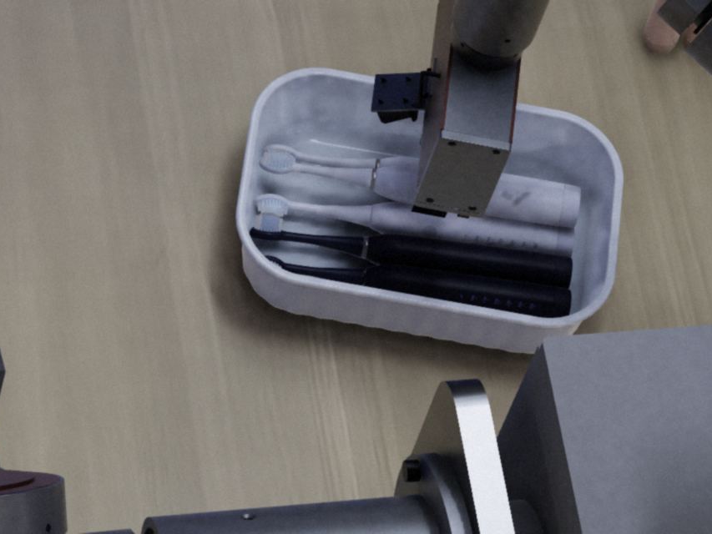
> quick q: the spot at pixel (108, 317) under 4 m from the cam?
yes
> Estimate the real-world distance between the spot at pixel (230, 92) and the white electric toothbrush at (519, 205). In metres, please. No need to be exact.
0.2
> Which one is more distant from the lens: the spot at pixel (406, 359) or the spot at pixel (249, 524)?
spot at pixel (406, 359)
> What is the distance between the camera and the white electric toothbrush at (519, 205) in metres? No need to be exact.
2.2
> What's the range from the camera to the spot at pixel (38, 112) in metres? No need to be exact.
2.2
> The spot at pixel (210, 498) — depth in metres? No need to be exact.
2.1
